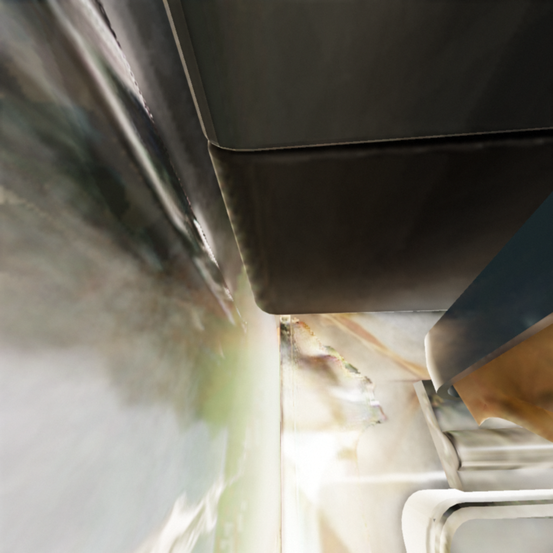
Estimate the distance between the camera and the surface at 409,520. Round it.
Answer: 4 in
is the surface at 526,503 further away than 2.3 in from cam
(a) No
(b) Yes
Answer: (b) Yes
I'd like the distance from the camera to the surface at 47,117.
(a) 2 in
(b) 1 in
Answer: (a) 2 in
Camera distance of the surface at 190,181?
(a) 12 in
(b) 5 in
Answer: (b) 5 in
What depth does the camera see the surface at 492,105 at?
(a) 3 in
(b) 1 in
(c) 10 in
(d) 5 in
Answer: (a) 3 in
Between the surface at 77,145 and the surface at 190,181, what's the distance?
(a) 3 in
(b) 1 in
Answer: (a) 3 in
